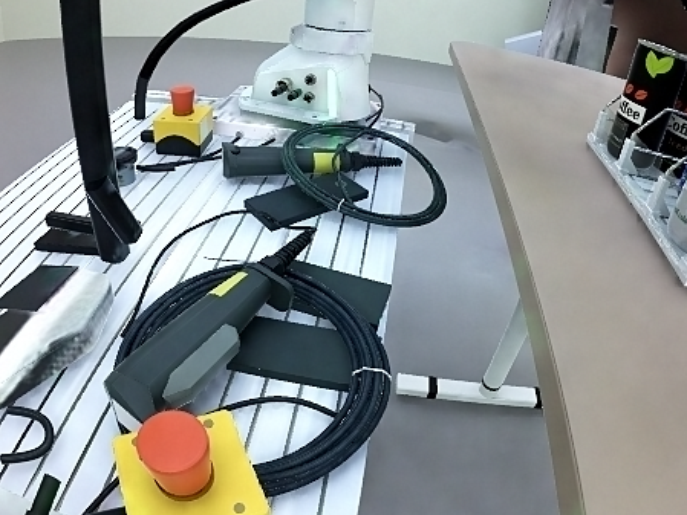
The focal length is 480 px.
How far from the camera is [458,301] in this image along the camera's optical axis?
1604mm

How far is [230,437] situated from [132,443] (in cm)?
5.8

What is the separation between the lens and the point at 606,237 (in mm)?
304

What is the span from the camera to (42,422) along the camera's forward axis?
29.7cm

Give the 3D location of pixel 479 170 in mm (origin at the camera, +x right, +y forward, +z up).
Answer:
(732, 2469, 467)

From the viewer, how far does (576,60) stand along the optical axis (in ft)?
6.915

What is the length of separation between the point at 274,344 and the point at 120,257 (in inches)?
8.00

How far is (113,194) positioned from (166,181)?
0.691 ft

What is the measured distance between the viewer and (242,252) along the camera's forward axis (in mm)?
510

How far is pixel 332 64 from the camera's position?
681 millimetres

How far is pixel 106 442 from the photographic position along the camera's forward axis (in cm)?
31.0

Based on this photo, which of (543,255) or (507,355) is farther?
(507,355)

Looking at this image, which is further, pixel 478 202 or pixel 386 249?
pixel 478 202

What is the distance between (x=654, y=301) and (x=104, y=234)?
478 millimetres

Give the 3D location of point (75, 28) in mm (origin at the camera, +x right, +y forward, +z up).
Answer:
(-221, 319, 187)

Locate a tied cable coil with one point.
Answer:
(320, 298)

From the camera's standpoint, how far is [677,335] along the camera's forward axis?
22.7 cm

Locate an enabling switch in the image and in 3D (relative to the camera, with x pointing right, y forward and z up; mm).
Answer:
(248, 167), at (-125, 614, 118)

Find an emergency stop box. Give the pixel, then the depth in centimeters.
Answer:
[178, 491], 21.3 centimeters

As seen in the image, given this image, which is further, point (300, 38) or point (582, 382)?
point (300, 38)
